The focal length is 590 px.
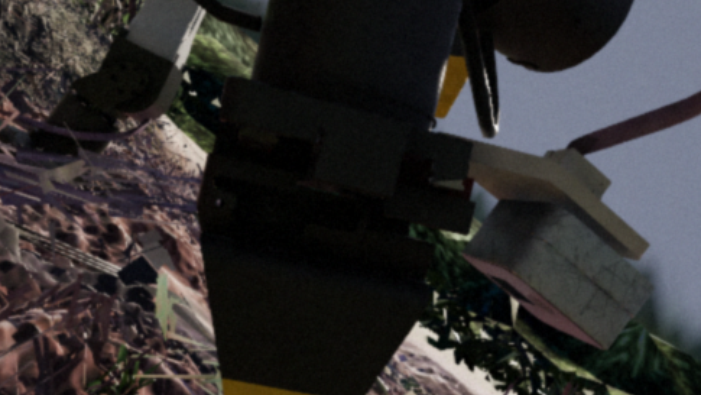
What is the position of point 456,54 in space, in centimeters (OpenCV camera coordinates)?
(9.9, -13.5, 56.4)

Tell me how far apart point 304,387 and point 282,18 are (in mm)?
98

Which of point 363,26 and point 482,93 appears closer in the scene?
point 363,26

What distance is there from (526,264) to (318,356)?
6.3 centimetres

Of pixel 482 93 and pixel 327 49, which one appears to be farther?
pixel 482 93

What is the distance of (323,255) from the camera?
15.3 cm

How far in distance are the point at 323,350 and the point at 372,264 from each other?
0.03 metres

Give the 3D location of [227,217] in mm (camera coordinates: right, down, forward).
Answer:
(-31, 5, 146)

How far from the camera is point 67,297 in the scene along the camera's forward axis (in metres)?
0.34

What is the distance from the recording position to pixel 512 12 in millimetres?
202

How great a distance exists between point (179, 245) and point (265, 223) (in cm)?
60.4

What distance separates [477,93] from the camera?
18.4 cm

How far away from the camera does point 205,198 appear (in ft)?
0.48

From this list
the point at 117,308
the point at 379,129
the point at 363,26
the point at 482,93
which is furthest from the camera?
the point at 117,308

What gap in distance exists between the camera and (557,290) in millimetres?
164

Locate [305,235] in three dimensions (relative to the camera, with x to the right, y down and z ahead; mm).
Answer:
(-12, 10, 150)

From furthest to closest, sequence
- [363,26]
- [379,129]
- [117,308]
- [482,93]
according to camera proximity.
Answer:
[117,308]
[482,93]
[363,26]
[379,129]

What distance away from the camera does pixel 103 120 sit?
0.58 meters

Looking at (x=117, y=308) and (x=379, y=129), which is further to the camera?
(x=117, y=308)

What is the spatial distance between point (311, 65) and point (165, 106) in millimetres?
509

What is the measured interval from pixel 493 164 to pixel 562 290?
4.0 cm

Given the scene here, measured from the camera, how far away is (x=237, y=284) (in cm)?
14.2

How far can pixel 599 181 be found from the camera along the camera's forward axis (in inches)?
8.29
